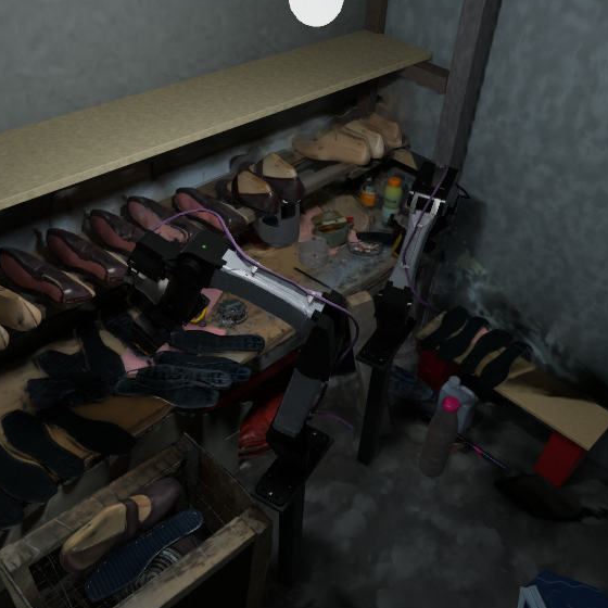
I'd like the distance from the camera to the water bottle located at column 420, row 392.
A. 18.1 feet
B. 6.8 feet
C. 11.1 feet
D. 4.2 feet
B. 6.8 feet
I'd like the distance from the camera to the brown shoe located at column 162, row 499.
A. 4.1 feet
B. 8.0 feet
A. 4.1 feet
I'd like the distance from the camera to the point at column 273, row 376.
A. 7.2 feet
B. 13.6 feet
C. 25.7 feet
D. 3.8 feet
A. 7.2 feet
